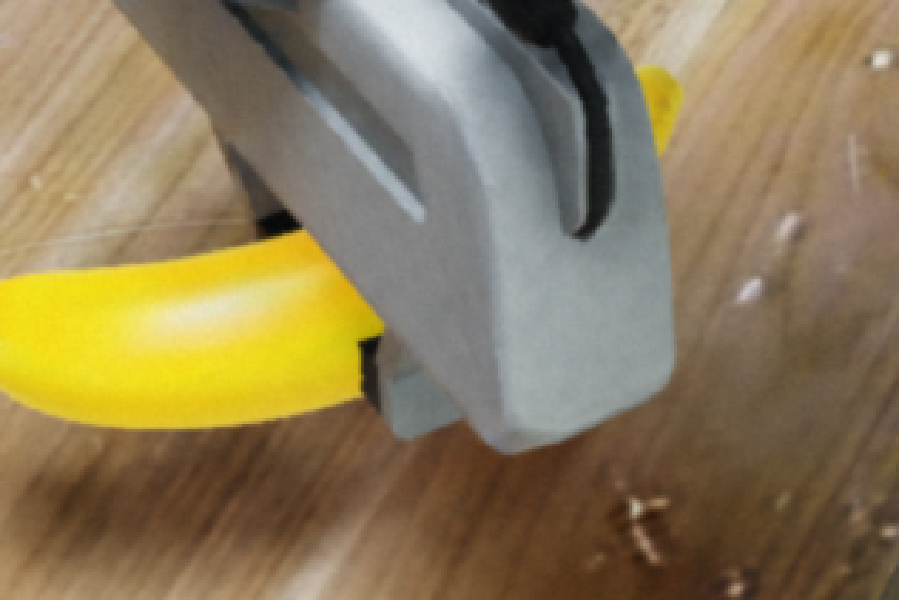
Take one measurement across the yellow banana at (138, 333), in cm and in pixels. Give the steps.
Real size ≈ 3.3 cm
Opposite edges: (137, 265), (140, 429)
Size in the image = √((140 - 137)² + (429 - 265)²) = 164 px
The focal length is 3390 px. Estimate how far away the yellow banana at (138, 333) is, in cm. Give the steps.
Depth = focal length × real size / size in the image = 3390 × 3.3 / 164 = 68.2 cm
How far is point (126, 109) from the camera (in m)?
0.861
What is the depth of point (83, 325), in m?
0.685
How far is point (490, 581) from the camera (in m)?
0.725
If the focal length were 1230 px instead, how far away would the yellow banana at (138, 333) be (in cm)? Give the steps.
Depth = focal length × real size / size in the image = 1230 × 3.3 / 164 = 24.8 cm
